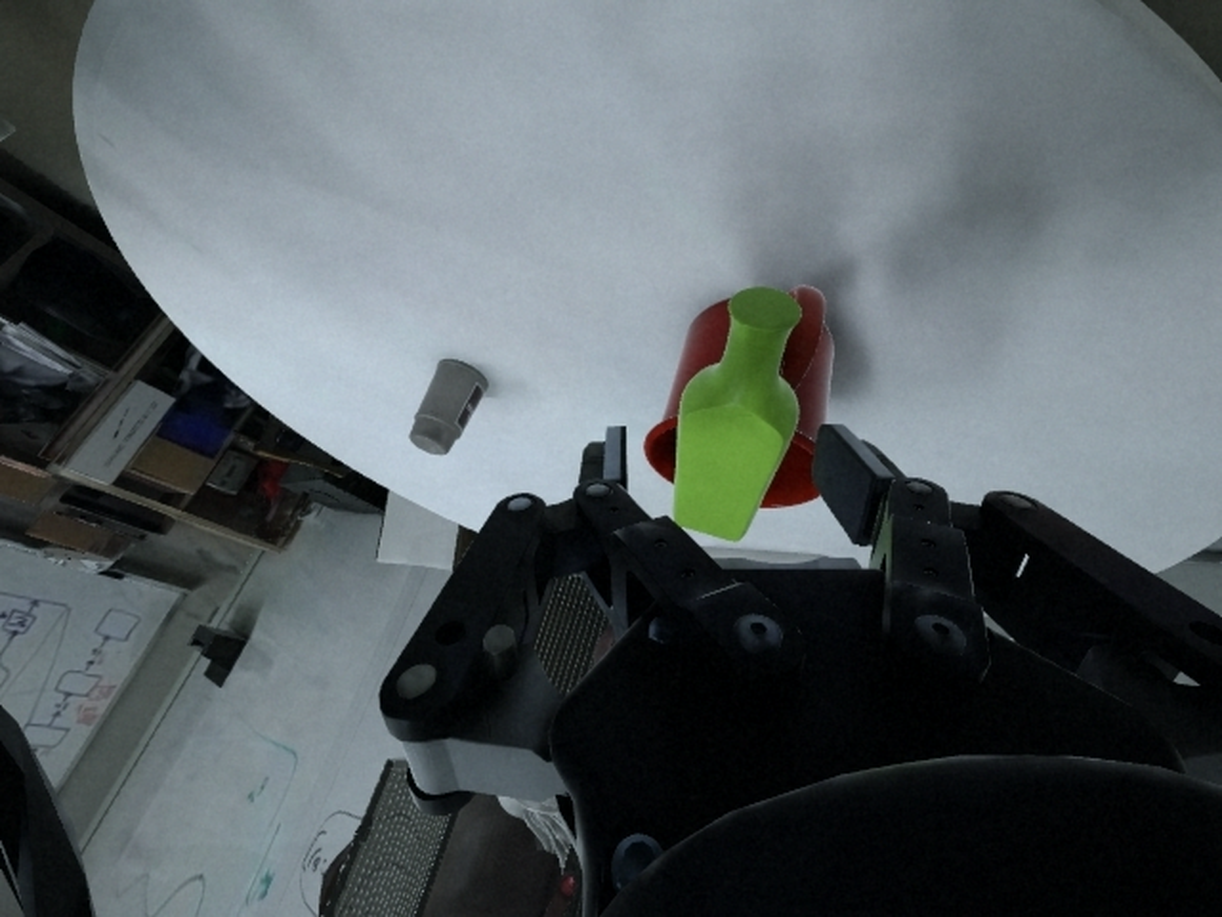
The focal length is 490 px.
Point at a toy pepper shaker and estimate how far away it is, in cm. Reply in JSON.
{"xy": [436, 434], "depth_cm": 36.7}
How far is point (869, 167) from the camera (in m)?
0.183
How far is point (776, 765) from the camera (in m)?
0.062
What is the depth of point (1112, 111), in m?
0.150
